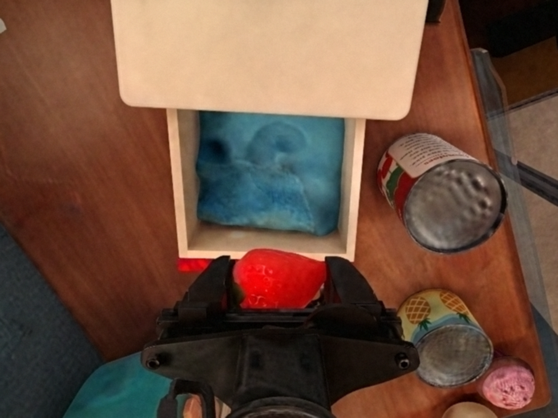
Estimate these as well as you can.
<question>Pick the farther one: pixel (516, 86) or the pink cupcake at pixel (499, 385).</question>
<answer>pixel (516, 86)</answer>
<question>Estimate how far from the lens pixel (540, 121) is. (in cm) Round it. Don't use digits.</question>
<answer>ninety-six centimetres</answer>
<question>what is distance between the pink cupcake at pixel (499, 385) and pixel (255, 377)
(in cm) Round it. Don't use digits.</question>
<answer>thirty-two centimetres</answer>
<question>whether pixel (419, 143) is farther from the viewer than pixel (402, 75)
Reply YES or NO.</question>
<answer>YES</answer>
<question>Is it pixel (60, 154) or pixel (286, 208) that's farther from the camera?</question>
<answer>pixel (60, 154)</answer>
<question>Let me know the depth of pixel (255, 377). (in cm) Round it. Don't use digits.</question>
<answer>thirteen centimetres</answer>
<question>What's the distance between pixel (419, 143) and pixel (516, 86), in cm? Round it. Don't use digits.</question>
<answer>sixty-three centimetres</answer>
